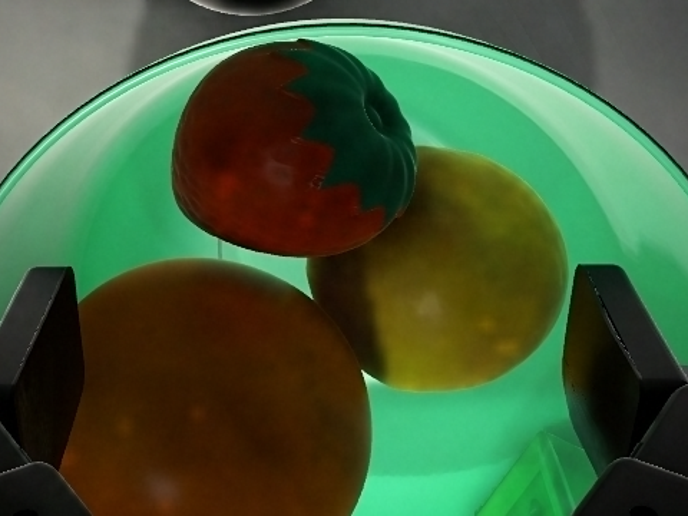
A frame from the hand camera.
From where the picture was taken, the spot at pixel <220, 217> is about 20.0 cm away.
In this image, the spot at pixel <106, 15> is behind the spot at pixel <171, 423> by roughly 5.6 cm.
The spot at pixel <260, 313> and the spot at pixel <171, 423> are 2.9 cm apart.
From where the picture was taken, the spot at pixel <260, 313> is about 20.7 cm away.
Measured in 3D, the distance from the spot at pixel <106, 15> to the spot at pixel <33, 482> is 16.6 cm.
